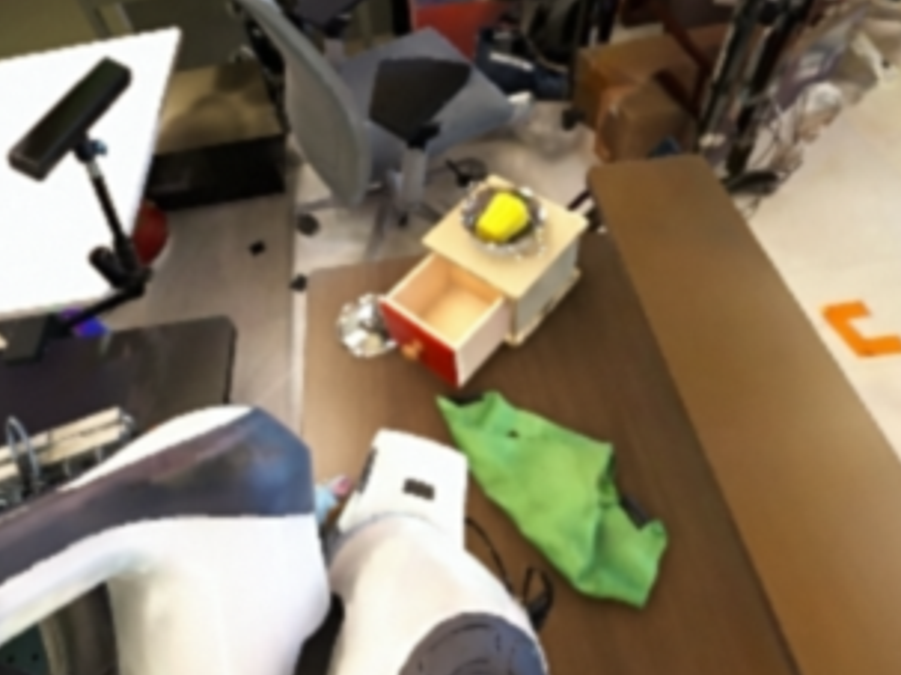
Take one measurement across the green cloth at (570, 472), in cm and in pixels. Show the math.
Actual span ≈ 12.4 cm
Opposite edges: (517, 523), (601, 443)
Span in the image = sqrt((601 - 517)^2 + (523 - 443)^2) = 116 px
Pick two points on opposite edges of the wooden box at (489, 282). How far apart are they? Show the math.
Actual span ≈ 18.3 cm
Opposite edges: (431, 230), (536, 323)
Span in the image = sqrt((536 - 431)^2 + (323 - 230)^2) = 140 px
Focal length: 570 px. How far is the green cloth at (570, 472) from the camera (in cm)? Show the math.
Distance from the camera = focal length * actual span / span in the image = 570 * 12.4 / 116 = 60.9 cm
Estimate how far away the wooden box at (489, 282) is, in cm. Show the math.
Distance from the camera = focal length * actual span / span in the image = 570 * 18.3 / 140 = 74.5 cm
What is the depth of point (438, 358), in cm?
67.6
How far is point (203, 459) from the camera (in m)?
0.24
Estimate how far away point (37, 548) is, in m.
0.20
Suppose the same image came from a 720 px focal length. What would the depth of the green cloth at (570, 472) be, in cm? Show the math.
Distance from the camera = focal length * actual span / span in the image = 720 * 12.4 / 116 = 77.0 cm
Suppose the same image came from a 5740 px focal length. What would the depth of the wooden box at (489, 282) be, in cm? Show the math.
Distance from the camera = focal length * actual span / span in the image = 5740 * 18.3 / 140 = 750.3 cm
